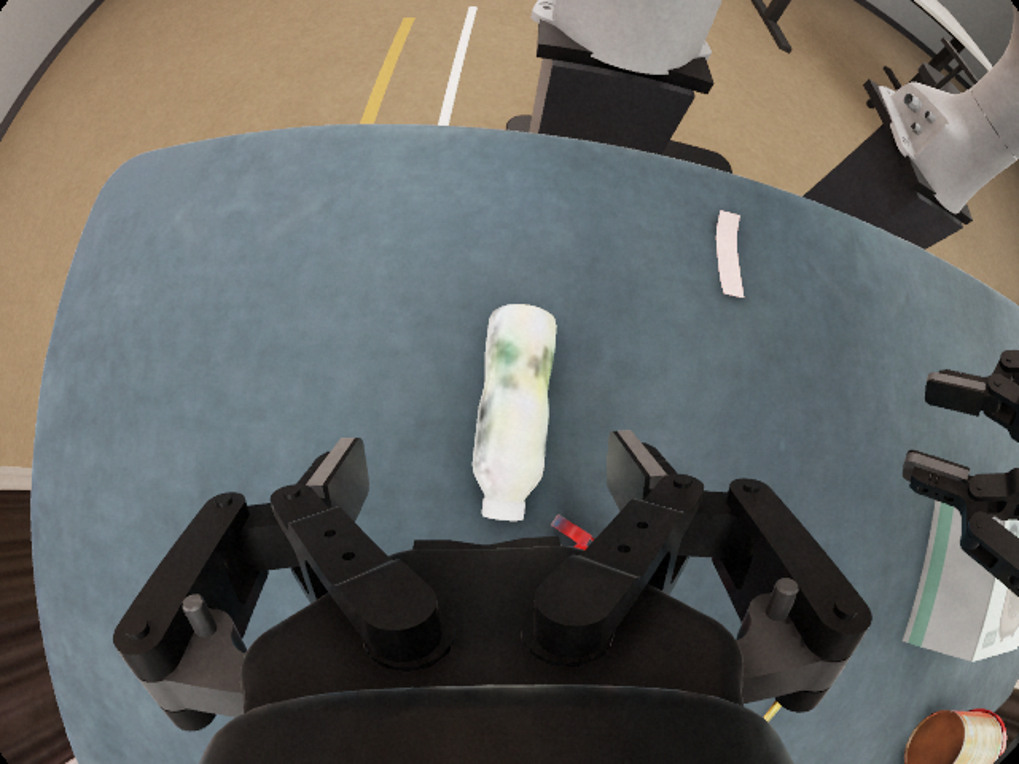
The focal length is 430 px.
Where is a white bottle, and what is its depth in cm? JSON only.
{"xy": [505, 384], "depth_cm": 22.2}
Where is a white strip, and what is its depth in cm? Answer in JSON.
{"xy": [733, 284], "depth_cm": 28.2}
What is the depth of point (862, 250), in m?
0.311
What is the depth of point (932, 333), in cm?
30.5
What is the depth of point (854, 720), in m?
0.224
